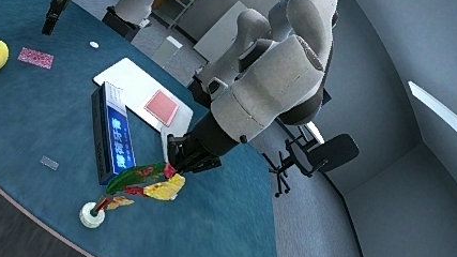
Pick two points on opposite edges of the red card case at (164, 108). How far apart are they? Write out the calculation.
Physical size ≈ 8.1 cm
Edges: (152, 98), (174, 116)
Apparent size = √((174 - 152)² + (116 - 98)²) = 28 px
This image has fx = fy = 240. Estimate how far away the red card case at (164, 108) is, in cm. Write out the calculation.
Distance from the camera = focal length · physical size / apparent size = 240 · 8.1 / 28 = 69.4 cm
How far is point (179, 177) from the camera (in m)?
0.250
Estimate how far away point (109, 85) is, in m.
0.485
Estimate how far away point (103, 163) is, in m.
0.396
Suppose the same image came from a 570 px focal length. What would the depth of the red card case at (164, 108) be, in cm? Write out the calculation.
Distance from the camera = focal length · physical size / apparent size = 570 · 8.1 / 28 = 164.9 cm
